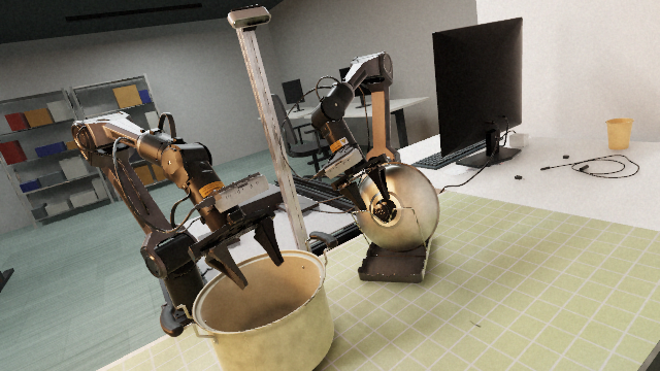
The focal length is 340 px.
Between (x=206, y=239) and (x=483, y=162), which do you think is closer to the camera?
(x=206, y=239)

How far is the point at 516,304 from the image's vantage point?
0.587 m

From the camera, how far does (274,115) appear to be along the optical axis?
0.833 m

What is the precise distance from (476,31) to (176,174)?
112.1cm

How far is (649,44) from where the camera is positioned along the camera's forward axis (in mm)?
1270

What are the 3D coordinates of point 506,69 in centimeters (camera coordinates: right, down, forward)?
(67.1, -44.0, 130.2)

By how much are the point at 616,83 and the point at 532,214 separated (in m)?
0.974

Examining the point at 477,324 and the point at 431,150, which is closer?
the point at 477,324

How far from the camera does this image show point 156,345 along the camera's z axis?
0.690 metres

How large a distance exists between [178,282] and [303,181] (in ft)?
2.959

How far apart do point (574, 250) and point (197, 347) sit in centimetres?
76.7

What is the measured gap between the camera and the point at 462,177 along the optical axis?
120.7 centimetres

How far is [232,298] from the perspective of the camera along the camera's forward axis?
658 millimetres

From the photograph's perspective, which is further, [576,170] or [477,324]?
[576,170]

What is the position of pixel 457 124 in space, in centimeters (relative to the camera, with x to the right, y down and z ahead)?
(45.4, -21.9, 122.3)

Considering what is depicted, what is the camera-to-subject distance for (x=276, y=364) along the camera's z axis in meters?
0.507

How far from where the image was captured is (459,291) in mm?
649
